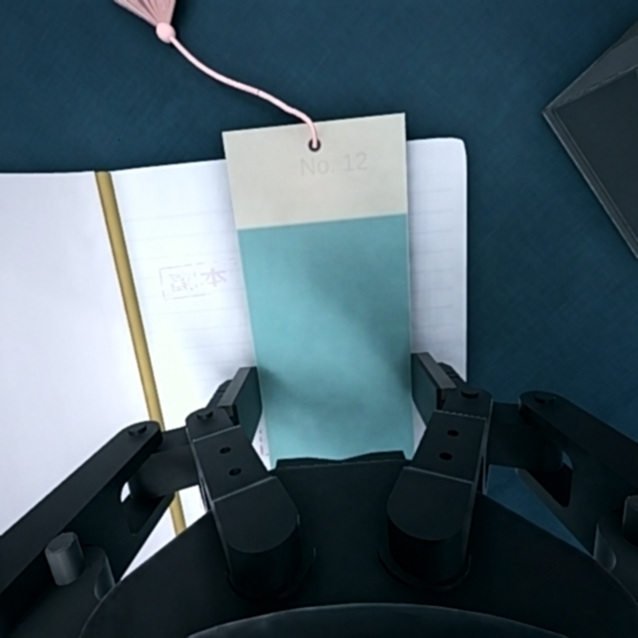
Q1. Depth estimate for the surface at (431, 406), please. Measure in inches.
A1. 4.9

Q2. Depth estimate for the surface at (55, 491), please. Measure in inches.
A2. 3.2

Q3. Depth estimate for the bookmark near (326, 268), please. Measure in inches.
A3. 5.6

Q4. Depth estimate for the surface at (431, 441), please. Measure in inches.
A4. 3.1

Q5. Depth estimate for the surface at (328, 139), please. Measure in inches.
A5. 5.2

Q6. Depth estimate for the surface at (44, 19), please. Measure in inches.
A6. 5.2

